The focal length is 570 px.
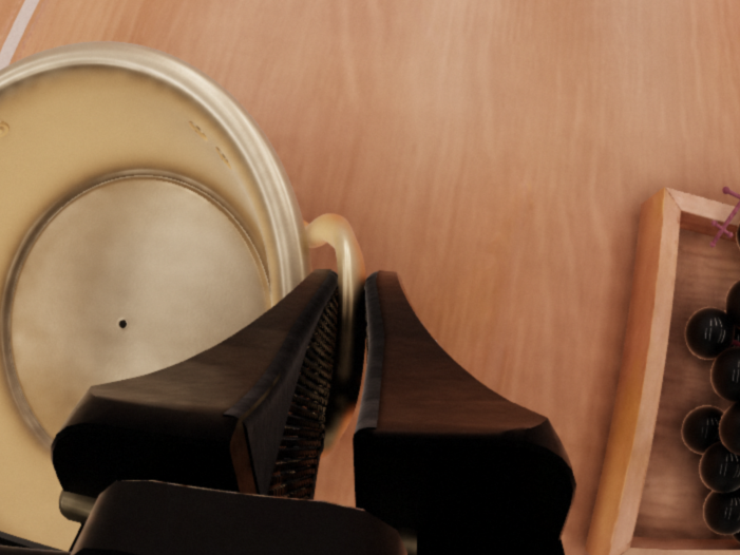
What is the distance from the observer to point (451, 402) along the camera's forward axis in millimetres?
65

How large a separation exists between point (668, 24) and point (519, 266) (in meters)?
0.167

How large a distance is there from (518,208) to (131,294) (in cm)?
16.6

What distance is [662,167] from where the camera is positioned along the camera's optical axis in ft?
0.806

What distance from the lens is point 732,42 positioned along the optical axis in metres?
0.258

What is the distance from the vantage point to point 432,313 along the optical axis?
0.778 feet

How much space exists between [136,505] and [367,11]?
0.277 meters

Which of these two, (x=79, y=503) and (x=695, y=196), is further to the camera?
(x=695, y=196)

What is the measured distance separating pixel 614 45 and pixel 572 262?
0.395ft

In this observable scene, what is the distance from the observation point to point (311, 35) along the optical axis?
0.263 meters

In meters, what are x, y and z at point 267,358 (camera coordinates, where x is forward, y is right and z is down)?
(0.079, -0.014, 0.011)

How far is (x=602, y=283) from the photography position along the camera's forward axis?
237 millimetres

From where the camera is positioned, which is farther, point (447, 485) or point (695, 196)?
point (695, 196)

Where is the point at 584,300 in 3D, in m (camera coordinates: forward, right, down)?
(0.236, 0.093, 0.011)

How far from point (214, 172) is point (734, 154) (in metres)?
0.249

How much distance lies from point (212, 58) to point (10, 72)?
0.401 feet

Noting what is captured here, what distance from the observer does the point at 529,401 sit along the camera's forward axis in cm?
22.9

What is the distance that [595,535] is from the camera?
0.685 ft

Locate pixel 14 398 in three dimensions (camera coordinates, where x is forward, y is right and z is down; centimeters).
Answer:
(20.2, -14.7, 5.2)

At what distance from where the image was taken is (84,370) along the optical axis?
0.661 feet
